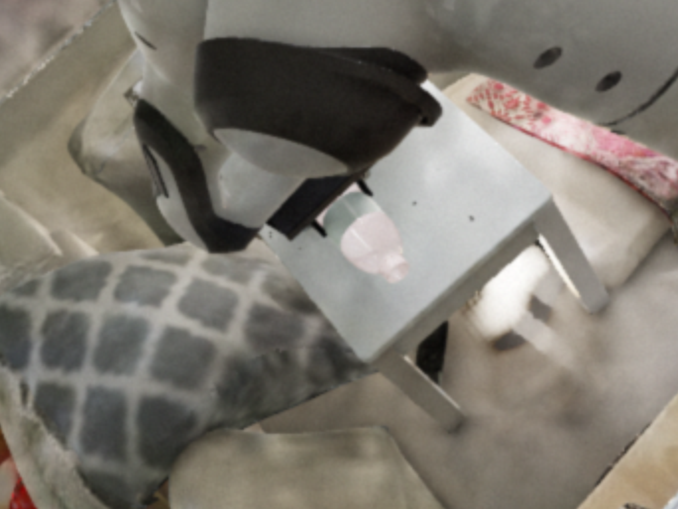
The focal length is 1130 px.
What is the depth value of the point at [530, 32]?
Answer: 0.48 metres
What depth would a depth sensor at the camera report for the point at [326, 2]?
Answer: 0.51 metres
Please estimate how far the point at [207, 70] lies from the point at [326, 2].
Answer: 0.06 metres
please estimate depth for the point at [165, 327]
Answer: 1.38 metres
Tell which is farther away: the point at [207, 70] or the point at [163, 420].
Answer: The point at [163, 420]
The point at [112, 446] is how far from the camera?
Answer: 1.31 metres
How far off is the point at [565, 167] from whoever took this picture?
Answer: 1.44 metres
